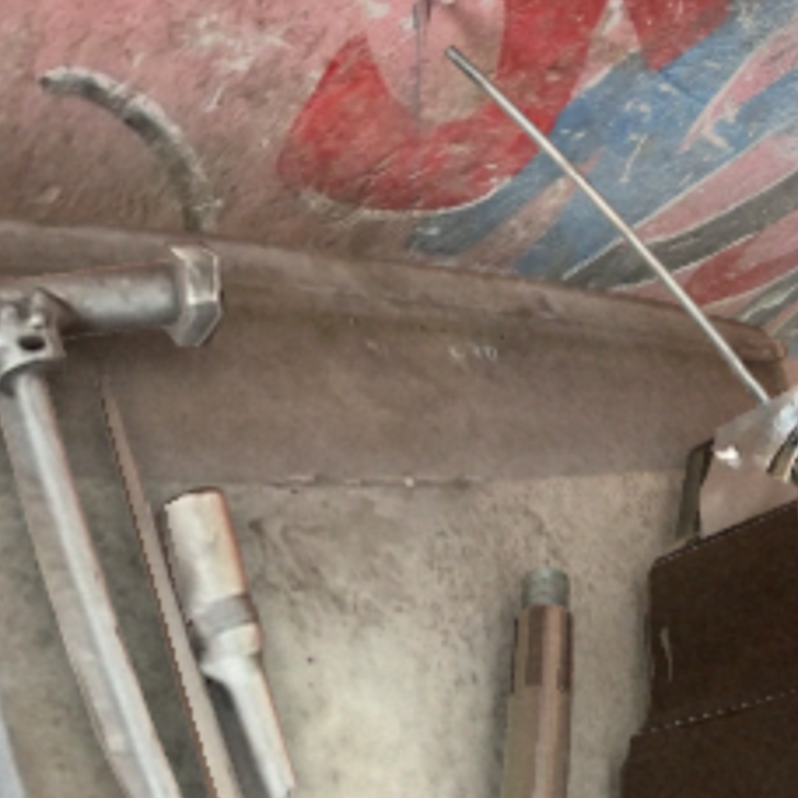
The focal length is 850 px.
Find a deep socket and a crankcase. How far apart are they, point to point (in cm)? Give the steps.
Deep socket: at (194, 537), depth ≈ 22.3 cm
Crankcase: at (743, 708), depth ≈ 24.7 cm
Gap across the image ≈ 18.6 cm
Depth gap = 24.7 − 22.3 = 2.4 cm
Straight-line distance = √(gap across the image² + depth gap²) = √(18.6² + 2.4²) = 18.8 cm
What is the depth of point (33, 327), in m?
0.22
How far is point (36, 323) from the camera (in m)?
0.22
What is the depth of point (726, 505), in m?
0.32
